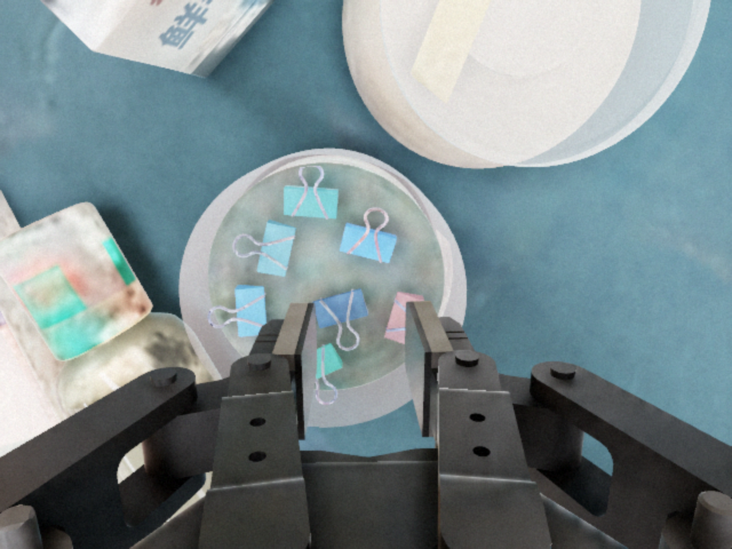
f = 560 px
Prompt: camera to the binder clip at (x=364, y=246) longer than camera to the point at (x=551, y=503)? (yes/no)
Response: yes

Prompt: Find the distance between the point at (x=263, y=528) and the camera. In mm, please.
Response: 62 mm

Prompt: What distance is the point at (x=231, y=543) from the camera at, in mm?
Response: 60 mm

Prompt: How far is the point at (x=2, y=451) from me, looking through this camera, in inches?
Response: 9.5 in

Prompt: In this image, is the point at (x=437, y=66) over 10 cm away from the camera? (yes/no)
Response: yes

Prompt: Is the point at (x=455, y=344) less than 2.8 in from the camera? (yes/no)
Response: no

